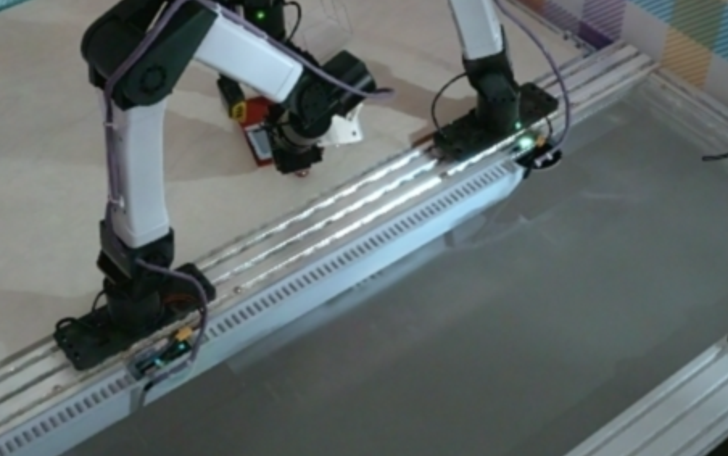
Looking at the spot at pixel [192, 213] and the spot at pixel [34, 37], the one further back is the spot at pixel [34, 37].
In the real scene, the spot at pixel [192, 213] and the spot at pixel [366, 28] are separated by 0.5 m, point to point.
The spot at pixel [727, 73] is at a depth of 1.6 m.
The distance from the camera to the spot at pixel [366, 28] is 1.8 m.
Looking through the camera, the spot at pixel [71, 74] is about 1.7 m away.
